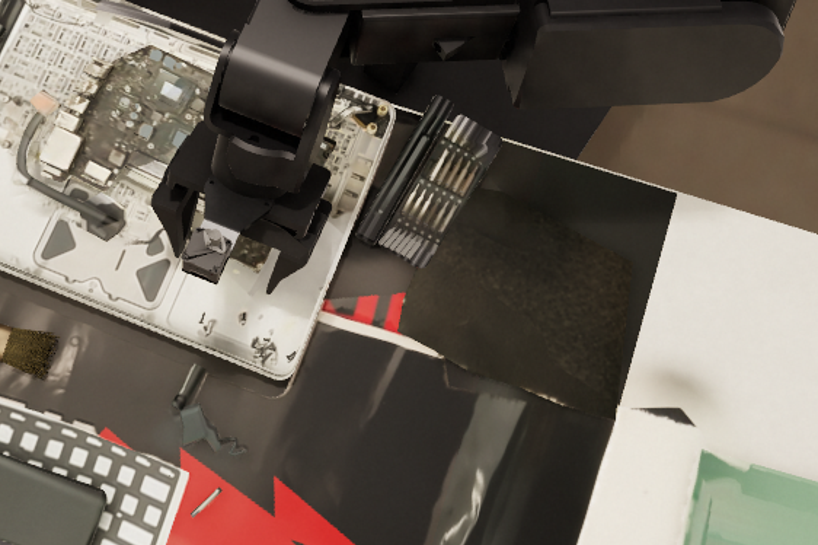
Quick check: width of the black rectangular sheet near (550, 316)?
roughly 16.4 centimeters

